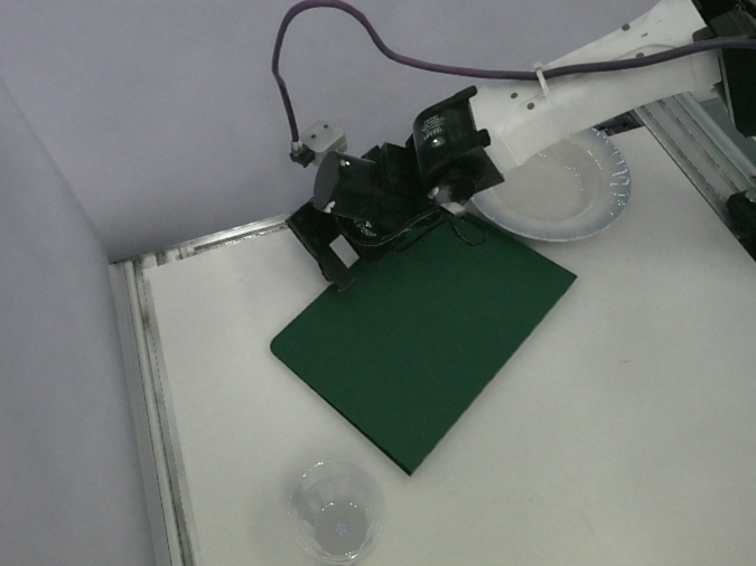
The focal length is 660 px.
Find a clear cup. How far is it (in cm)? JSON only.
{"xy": [339, 489], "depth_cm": 62.3}
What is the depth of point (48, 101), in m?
0.658
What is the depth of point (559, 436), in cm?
68.1
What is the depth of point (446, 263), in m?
0.787
